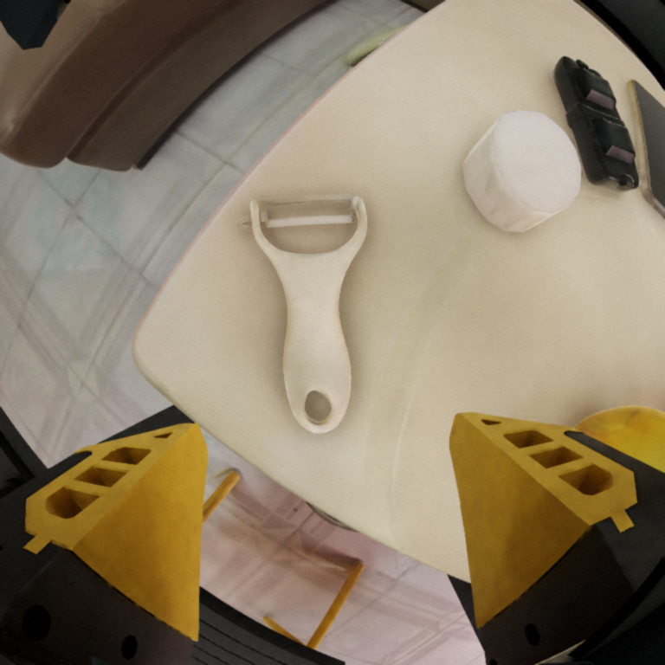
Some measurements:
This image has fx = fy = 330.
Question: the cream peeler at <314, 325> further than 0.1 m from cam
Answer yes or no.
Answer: yes

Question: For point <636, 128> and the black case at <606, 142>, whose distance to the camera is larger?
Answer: Point <636, 128> lies farther out.

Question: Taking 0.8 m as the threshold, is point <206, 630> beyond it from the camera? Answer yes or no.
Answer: no

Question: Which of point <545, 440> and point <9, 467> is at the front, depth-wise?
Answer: Point <545, 440> is closest.

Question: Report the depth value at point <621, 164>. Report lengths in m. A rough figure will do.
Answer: Roughly 0.14 m from the viewpoint.

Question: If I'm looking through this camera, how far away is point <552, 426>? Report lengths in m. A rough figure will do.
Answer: 0.07 m or so.

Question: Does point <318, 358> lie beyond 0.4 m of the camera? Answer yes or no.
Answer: no

